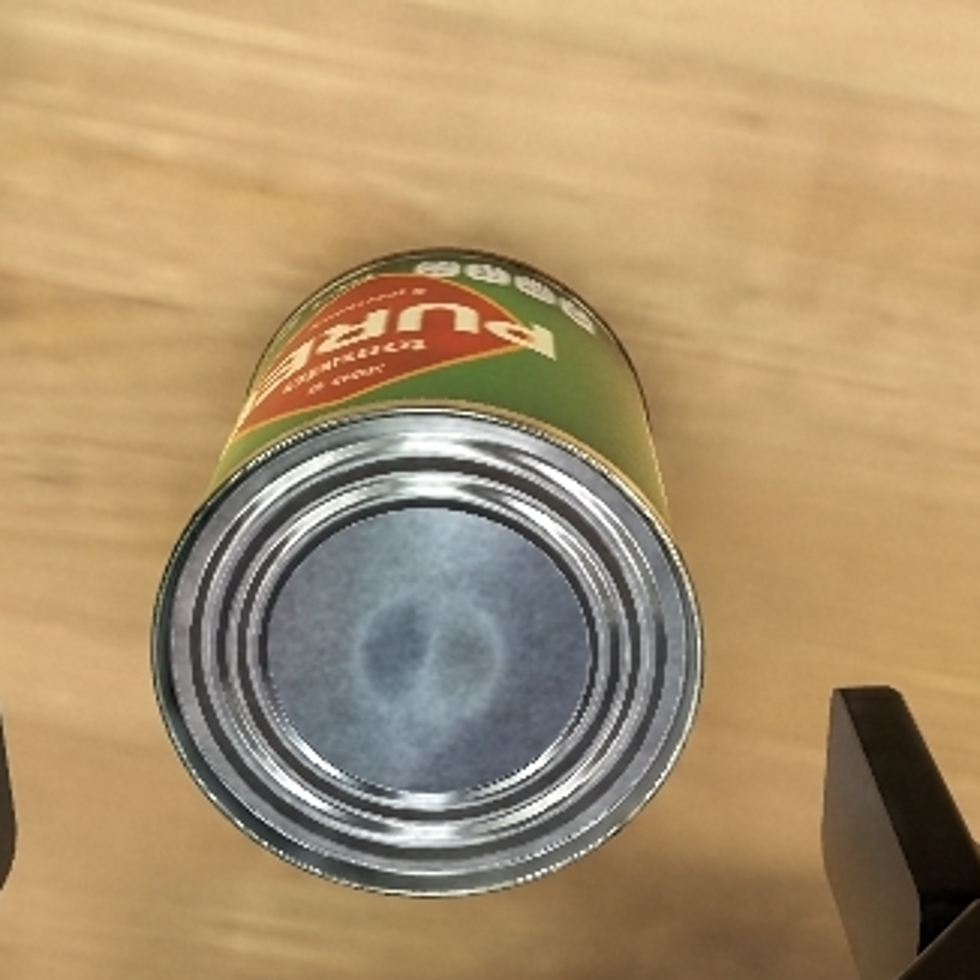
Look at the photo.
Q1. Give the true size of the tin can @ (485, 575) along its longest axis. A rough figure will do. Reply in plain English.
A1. Physically, the tin can @ (485, 575) is about 9 cm in length.

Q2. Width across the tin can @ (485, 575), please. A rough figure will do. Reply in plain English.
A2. The physical width of the tin can @ (485, 575) comes out to 7 cm.

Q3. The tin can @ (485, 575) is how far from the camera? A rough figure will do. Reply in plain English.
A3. The range from the camera to the tin can @ (485, 575) is 20 cm.

